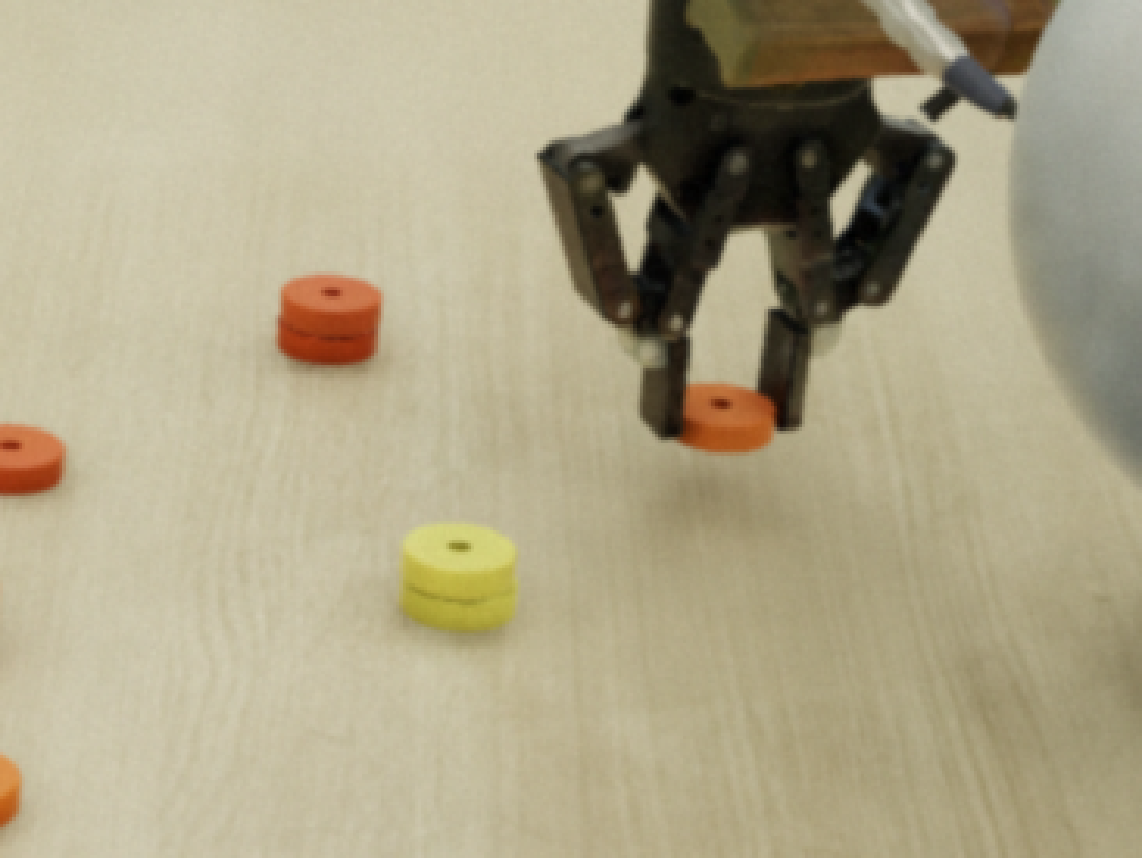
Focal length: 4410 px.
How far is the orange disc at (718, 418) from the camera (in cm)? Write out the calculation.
True size ≈ 3.1 cm
Opposite edges: (684, 418), (776, 418)
Apparent size = 776 - 684 = 92 px
Depth = focal length * true size / apparent size = 4410 * 3.1 / 92 = 148.6 cm
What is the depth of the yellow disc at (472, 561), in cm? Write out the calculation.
True size ≈ 3.6 cm
Opposite edges: (399, 561), (517, 561)
Apparent size = 517 - 399 = 118 px
Depth = focal length * true size / apparent size = 4410 * 3.6 / 118 = 134.5 cm
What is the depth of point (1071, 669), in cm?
135.1
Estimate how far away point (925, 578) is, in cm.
140.7
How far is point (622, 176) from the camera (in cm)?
140.6
